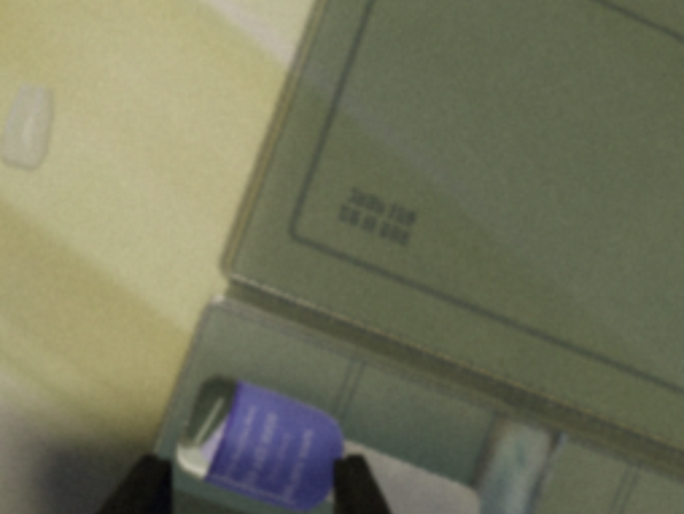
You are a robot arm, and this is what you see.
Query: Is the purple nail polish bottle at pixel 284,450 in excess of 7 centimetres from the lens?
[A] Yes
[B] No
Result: [A] Yes
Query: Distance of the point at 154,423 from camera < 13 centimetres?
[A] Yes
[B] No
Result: [B] No
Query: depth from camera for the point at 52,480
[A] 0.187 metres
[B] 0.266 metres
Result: [A] 0.187 metres
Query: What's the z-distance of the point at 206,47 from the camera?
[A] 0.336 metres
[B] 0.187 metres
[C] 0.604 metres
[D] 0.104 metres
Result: [B] 0.187 metres
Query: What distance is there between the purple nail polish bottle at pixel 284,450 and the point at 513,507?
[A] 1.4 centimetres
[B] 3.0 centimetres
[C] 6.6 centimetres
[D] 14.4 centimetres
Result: [C] 6.6 centimetres
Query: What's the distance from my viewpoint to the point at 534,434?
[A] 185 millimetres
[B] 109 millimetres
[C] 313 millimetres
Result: [A] 185 millimetres
